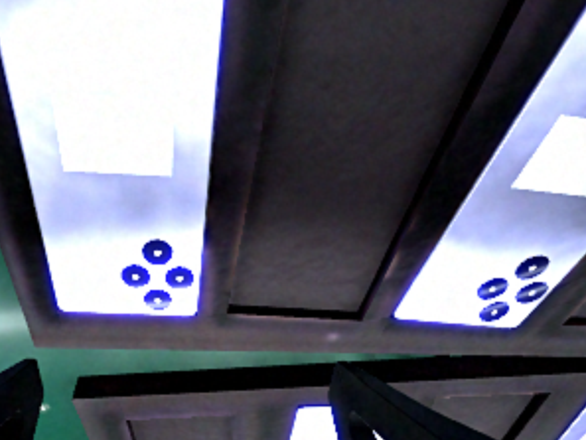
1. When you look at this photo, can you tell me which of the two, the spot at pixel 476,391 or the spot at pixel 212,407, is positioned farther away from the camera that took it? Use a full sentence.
When the spot at pixel 476,391 and the spot at pixel 212,407 are compared by camera distance, the farther is the spot at pixel 476,391.
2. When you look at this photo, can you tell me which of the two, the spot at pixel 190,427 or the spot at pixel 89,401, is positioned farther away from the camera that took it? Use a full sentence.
When the spot at pixel 190,427 and the spot at pixel 89,401 are compared by camera distance, the farther is the spot at pixel 190,427.
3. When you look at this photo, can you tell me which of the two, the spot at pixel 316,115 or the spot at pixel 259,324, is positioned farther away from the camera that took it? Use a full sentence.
When the spot at pixel 316,115 and the spot at pixel 259,324 are compared by camera distance, the farther is the spot at pixel 259,324.
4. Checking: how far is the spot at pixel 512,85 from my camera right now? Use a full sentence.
The distance between the lens and the spot at pixel 512,85 is 17.8 cm.
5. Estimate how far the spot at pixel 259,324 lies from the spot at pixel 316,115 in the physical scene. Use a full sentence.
In the real scene, the spot at pixel 316,115 and the spot at pixel 259,324 are separated by 10.9 cm, point to point.
